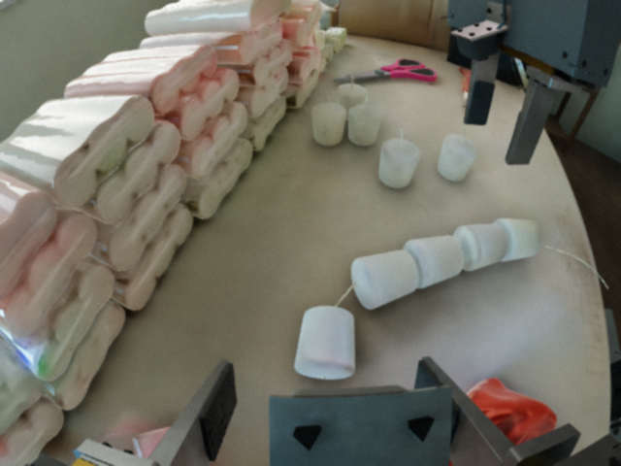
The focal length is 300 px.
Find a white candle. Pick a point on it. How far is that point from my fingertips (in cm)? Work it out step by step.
Where the fingertips would meet: at (326, 386), depth ≈ 12.9 cm
White candle: at (319, 349), depth ≈ 16.4 cm
Ahead = object depth - fingertip depth = 16.4 - 12.9 = 3.5 cm
Right of the fingertips ≈ -0.2 cm
Down from the fingertips ≈ -0.5 cm
Total distance = √(ahead² + right² + down²) = √(3.5² + (-0.2)² + (-0.5)²) = 3.5 cm
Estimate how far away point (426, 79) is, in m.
0.443
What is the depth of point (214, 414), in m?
0.095
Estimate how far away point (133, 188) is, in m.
0.191
